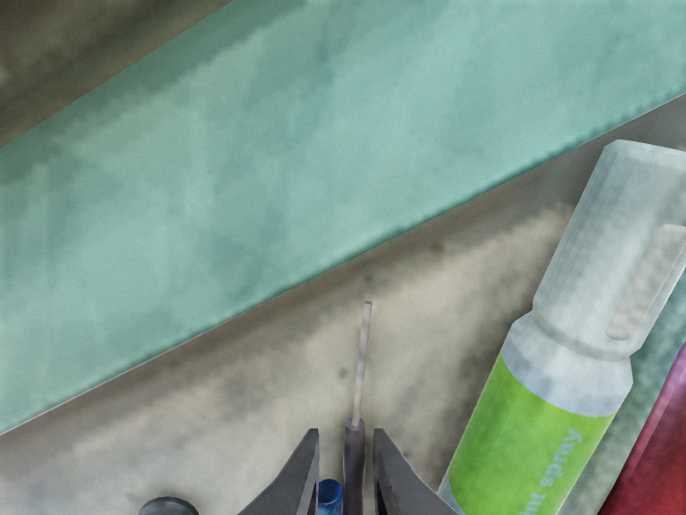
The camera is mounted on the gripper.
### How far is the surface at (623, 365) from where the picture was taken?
3.7 in

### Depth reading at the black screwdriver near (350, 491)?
5.2 in

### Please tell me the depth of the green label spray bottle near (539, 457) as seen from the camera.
3.9 in

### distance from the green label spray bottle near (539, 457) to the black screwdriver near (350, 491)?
2.5 in

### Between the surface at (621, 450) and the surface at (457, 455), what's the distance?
1.7 in

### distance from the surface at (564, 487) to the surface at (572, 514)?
1.1 in

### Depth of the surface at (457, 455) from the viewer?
4.7 in

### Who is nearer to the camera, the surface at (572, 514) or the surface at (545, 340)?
The surface at (545, 340)

